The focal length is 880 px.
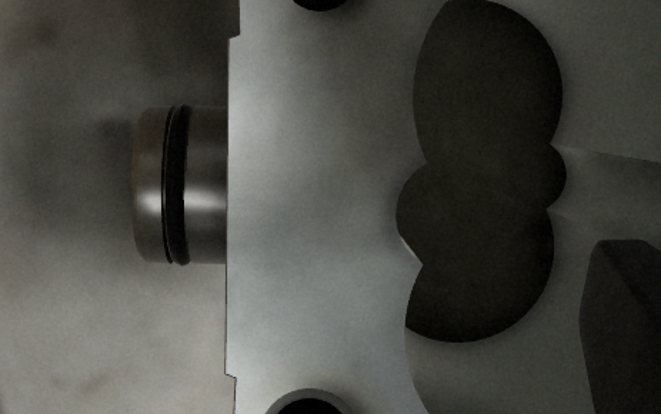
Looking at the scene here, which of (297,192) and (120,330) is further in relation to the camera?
(120,330)

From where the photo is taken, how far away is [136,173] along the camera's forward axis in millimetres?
142

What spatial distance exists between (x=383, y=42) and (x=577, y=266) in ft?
0.267

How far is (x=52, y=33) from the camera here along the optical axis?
185mm

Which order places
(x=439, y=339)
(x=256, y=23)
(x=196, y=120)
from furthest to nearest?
(x=439, y=339)
(x=196, y=120)
(x=256, y=23)

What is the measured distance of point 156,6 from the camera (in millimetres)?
186

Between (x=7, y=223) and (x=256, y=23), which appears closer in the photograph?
(x=256, y=23)

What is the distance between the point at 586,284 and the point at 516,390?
0.290 feet

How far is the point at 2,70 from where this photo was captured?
184 mm

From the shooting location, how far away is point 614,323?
0.240ft

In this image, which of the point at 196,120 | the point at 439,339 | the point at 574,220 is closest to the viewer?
the point at 196,120

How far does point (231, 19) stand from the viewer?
0.618 feet

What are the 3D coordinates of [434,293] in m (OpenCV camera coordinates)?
(0.023, 0.019, 0.198)

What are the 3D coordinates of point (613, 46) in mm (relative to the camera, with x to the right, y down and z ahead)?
(50, -28, 156)

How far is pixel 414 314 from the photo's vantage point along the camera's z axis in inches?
7.81

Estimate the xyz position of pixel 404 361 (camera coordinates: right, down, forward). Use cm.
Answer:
(1.1, 2.2, 12.6)

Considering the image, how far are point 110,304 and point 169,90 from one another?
48 millimetres

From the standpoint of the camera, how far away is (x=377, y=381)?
0.126 m

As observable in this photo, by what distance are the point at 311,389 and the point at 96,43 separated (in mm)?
97

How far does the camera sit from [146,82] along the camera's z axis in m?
0.188

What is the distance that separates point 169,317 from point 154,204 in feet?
0.187

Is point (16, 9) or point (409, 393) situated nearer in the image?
point (409, 393)
